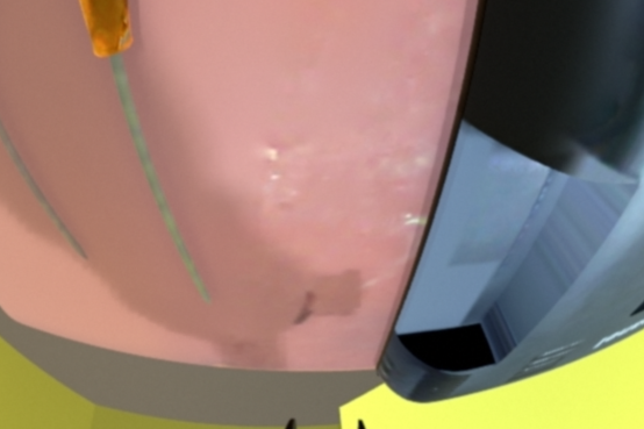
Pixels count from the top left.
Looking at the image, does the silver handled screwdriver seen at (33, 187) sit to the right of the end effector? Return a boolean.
False
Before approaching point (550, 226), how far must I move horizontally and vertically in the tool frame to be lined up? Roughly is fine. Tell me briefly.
You'd move 0.10 m right and 0.05 m up.
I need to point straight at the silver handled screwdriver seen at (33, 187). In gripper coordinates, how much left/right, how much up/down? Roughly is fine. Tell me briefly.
Move the gripper 0.14 m left and 0.08 m up.
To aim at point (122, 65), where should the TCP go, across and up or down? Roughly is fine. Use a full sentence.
To point right at point (122, 65), I need to shift 0.06 m left and 0.12 m up.
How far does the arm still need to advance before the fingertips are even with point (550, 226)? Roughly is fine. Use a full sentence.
To be level with point (550, 226), the gripper must still advance 0.05 m.
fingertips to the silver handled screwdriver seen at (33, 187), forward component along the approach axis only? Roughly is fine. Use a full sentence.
The forward distance from the fingertips along the approach axis to the silver handled screwdriver seen at (33, 187) is 0.03 m.
